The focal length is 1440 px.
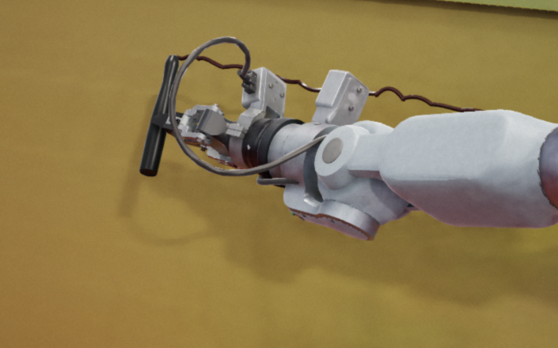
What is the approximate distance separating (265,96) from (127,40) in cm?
40.3

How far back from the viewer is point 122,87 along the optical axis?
5.993 ft

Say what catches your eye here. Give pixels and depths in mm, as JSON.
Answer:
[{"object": "black handle", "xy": [151, 157], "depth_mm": 1521}, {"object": "dark brown jump rope", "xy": [418, 97], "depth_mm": 1459}]

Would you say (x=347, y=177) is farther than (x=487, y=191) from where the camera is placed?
Yes

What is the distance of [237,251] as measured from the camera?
1.821 meters

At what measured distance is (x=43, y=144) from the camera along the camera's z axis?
1.915 metres

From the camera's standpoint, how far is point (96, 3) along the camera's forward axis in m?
1.806

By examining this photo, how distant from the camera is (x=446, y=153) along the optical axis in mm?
1189

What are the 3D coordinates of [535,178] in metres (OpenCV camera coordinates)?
(0.201, 0.003, 1.126)

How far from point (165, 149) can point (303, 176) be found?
0.502 metres

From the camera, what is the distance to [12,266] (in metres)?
2.009

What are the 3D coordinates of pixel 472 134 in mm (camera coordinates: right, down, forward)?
(158, -32, 1175)

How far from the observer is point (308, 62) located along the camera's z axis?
5.545 feet

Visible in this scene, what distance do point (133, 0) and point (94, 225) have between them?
322 mm

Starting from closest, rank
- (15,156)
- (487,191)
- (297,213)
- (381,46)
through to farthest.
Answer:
(487,191) → (297,213) → (381,46) → (15,156)

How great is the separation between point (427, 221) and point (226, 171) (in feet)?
1.457

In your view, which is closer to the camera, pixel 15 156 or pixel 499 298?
pixel 499 298

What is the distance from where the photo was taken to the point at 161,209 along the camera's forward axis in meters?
1.857
